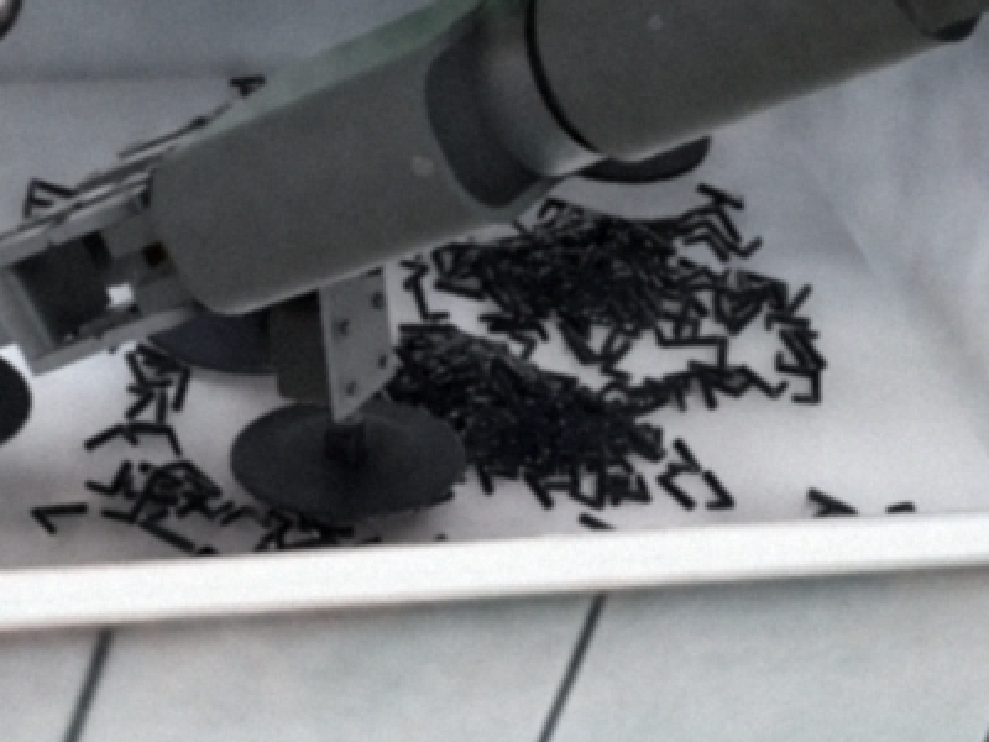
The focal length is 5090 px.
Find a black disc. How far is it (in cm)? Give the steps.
Pixel: (404, 476)
Opposite edges: (229, 460), (464, 460)
Span in the image = 464 − 229 = 235 px
Physical span ≈ 6.3 cm
Distance = focal length × physical span ÷ span in the image = 5090 × 6.3 ÷ 235 = 136.5 cm
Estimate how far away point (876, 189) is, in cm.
153.0
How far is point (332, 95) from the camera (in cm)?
112.5
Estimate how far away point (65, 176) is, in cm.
148.1
